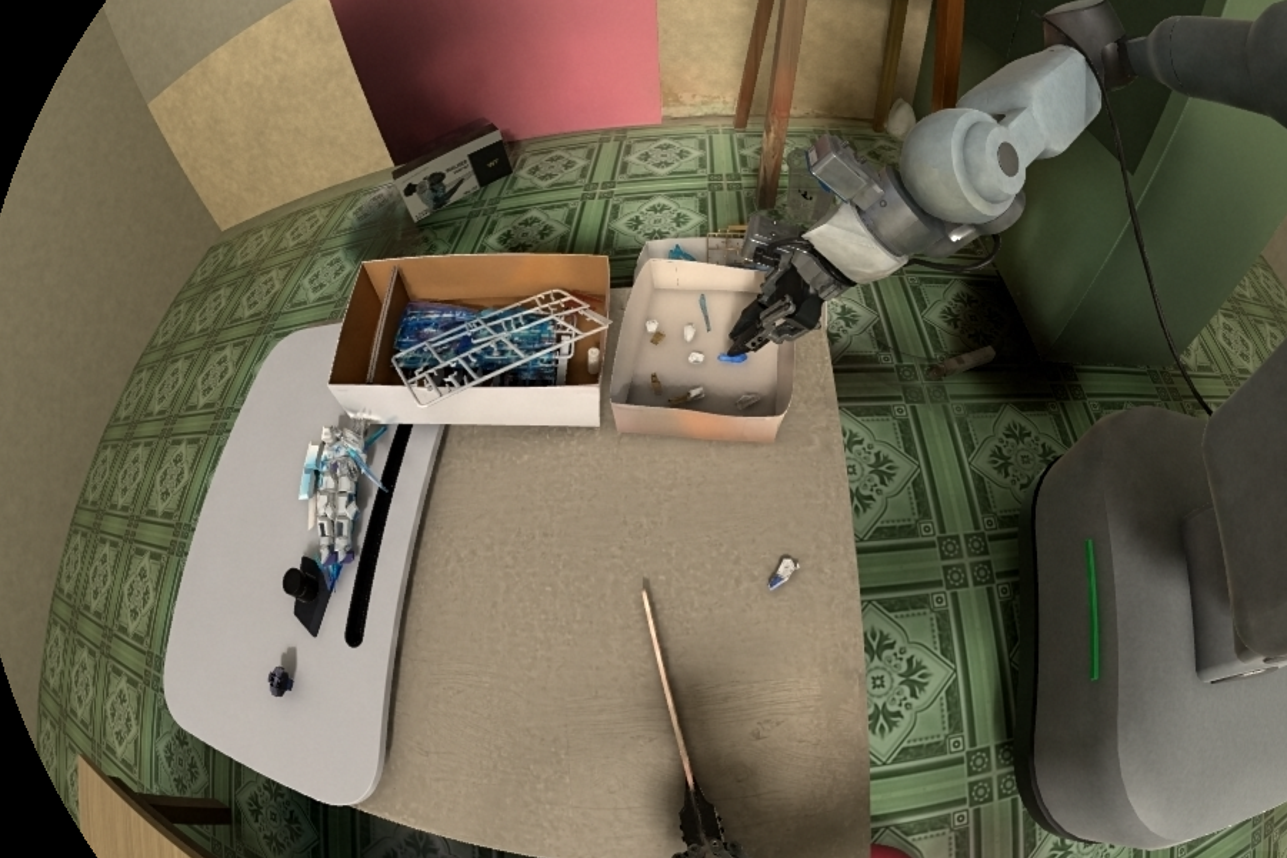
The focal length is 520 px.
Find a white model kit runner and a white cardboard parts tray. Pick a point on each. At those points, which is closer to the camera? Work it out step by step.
White model kit runner: pixel (602, 321), depth ≈ 51.0 cm
White cardboard parts tray: pixel (636, 364), depth ≈ 57.2 cm
Compare the depths: 51.0 < 57.2
Closer: white model kit runner
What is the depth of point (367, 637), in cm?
38.6
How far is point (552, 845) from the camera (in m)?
0.32
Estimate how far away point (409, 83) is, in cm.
116.0
